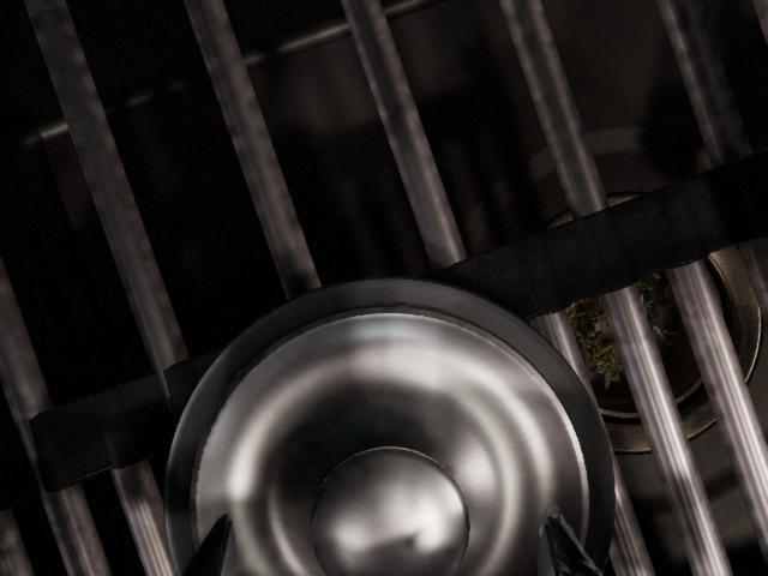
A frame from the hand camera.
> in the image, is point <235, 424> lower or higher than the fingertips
higher
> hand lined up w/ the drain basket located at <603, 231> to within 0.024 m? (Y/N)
N
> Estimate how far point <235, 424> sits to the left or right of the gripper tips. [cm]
3.0 cm to the left
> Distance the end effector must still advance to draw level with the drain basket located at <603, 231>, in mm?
54 mm
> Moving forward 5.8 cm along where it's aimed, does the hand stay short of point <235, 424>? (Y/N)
N
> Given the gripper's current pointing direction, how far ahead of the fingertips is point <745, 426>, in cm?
3.0 cm
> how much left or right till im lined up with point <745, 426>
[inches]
3.0 in to the right
